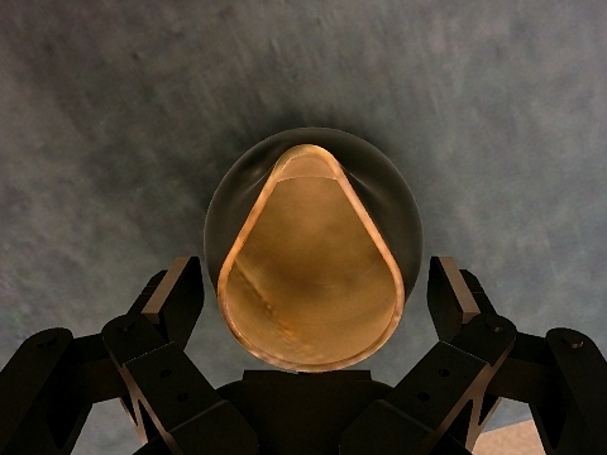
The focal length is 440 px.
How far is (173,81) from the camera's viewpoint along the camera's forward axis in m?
0.186

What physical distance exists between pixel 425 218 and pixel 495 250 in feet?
0.130

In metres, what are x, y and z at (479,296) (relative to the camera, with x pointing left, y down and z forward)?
(-0.057, 0.022, 0.139)

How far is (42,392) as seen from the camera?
4.11 inches

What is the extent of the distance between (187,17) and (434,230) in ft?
0.460

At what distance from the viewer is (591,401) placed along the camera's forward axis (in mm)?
93

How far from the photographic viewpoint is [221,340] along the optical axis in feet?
0.798

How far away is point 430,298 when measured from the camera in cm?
16.1

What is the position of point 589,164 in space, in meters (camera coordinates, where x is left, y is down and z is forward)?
(-0.128, -0.028, 0.190)

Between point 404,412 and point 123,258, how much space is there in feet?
0.581

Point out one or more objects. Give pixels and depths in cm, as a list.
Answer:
- black pitcher [309,216]: 20.5 cm

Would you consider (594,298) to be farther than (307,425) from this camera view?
Yes

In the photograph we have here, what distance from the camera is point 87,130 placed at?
0.198m

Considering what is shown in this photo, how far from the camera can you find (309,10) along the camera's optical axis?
0.562 feet

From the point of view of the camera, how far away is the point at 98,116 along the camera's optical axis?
19.5 centimetres

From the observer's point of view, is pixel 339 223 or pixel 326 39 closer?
pixel 326 39

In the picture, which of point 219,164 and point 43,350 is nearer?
point 43,350
